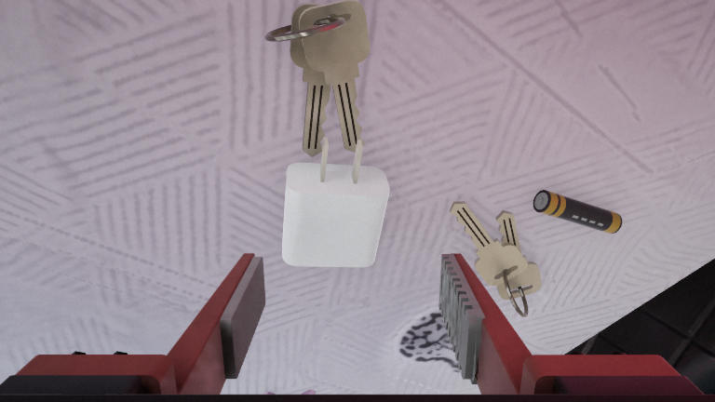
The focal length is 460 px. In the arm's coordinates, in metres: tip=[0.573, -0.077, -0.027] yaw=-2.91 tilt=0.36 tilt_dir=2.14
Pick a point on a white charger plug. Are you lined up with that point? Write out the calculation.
White charger plug: pixel (341, 221)
Going straight down, the gripper lands at: (344, 230)
Error right in the image ≈ -0.001 m
Error up in the image ≈ 0.004 m
Image right, in the arm's axes = (cos(yaw), sin(yaw)) = (cos(-2.91), sin(-2.91)) = (-0.973, -0.230)
Image up, in the arm's axes = (-sin(yaw), cos(yaw)) = (0.230, -0.973)
Move = error right · image right + error up · image up = -0.001 · (-0.973, -0.230) + 0.004 · (0.230, -0.973) = (0.002, -0.004) m
New position = tip + move = (0.573, -0.077) + (0.002, -0.004) = (0.575, -0.081) m
Distance to move = √(0.002² + (-0.004)²) = 0.004 m
Lined up (within 0.02 m)? 0.004 < 0.02, so yes
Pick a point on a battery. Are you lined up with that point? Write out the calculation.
Battery: pixel (569, 209)
Going straight down, the gripper lands at: (344, 230)
Error right in the image ≈ 0.102 m
Error up in the image ≈ -0.009 m (as if seen from straight overhead; perspective puts the point's pixel above the landing spot)
Image right, in the arm's axes = (cos(yaw), sin(yaw)) = (cos(-2.91), sin(-2.91)) = (-0.973, -0.230)
Image up, in the arm's axes = (-sin(yaw), cos(yaw)) = (0.230, -0.973)
Move = error right · image right + error up · image up = 0.102 · (-0.973, -0.230) + (-0.009) · (0.230, -0.973) = (-0.101, -0.015) m
New position = tip + move = (0.573, -0.077) + (-0.101, -0.015) = (0.472, -0.092) m
Distance to move = √((-0.101)² + (-0.015)²) = 0.102 m
Lined up (within 0.02 m)? 0.102 ≥ 0.02, so no
